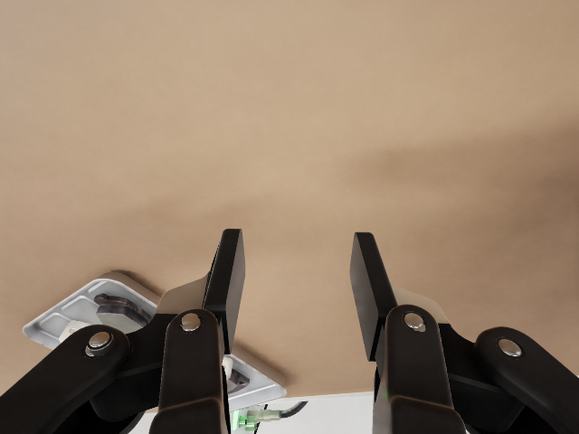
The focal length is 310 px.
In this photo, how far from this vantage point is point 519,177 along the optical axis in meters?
0.187

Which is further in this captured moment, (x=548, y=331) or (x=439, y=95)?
(x=548, y=331)

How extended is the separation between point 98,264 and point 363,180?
210 mm

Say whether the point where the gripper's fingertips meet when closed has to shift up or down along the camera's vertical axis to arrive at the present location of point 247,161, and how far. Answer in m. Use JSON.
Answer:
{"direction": "up", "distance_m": 0.045}

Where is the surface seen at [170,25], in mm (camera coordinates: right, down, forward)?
(-54, -87, 142)

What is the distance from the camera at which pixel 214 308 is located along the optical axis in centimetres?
8.1

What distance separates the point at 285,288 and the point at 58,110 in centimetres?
19.0

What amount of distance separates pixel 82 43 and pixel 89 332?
0.465 ft

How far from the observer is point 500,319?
27.7cm

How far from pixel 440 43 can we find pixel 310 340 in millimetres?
263

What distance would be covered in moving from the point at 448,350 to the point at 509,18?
147 mm

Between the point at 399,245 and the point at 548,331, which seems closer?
the point at 399,245

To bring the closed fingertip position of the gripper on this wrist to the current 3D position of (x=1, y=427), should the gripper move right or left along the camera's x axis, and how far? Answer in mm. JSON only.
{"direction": "left", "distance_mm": 53}

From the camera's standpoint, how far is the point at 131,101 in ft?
0.537

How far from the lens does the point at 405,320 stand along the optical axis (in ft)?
0.240

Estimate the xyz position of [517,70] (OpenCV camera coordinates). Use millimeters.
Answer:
(109, -71, 150)

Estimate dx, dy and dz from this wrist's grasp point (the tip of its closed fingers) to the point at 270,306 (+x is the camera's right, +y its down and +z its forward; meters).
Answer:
(-0.020, 0.066, 0.155)

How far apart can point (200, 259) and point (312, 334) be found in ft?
0.448

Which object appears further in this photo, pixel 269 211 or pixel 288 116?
pixel 269 211

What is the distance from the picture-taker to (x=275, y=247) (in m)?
0.228

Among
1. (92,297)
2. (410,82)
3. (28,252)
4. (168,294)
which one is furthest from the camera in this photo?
(92,297)

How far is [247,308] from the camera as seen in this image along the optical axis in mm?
276

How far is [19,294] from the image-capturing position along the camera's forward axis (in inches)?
10.66

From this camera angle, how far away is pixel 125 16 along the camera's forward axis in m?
0.140

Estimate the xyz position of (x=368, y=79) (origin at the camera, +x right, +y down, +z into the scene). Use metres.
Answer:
(0.039, -0.068, 0.154)

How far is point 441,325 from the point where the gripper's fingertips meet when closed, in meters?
0.055

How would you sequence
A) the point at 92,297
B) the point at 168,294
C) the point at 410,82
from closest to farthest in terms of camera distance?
the point at 168,294
the point at 410,82
the point at 92,297
